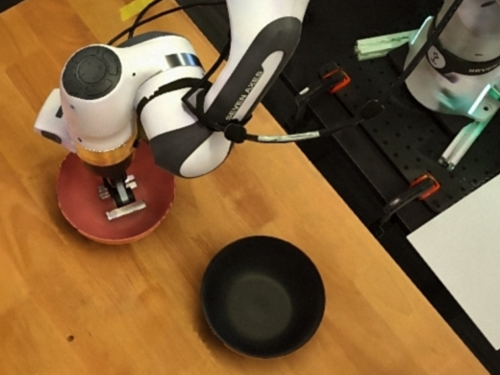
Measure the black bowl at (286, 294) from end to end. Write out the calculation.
True size ≈ 17.2 cm
Opposite edges: (200, 297), (325, 297)
Size in the image = 325 - 200 = 125 px
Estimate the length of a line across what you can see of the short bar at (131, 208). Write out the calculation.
True size ≈ 5.8 cm
Opposite edges: (107, 217), (145, 204)
Size in the image = √((145 - 107)² + (217 - 204)²) = 40 px
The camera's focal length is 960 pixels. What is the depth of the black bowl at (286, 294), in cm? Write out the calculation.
Distance = focal length · true size / size in the image = 960 · 17.2 / 125 = 132.1 cm
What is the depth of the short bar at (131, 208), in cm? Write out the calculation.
Distance = focal length · true size / size in the image = 960 · 5.8 / 40 = 139.2 cm
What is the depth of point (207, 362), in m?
1.31
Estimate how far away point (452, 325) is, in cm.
210.4
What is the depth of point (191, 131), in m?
1.08
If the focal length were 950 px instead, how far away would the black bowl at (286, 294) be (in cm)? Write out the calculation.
Distance = focal length · true size / size in the image = 950 · 17.2 / 125 = 130.7 cm
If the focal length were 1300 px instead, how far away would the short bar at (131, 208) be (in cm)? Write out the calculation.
Distance = focal length · true size / size in the image = 1300 · 5.8 / 40 = 188.5 cm
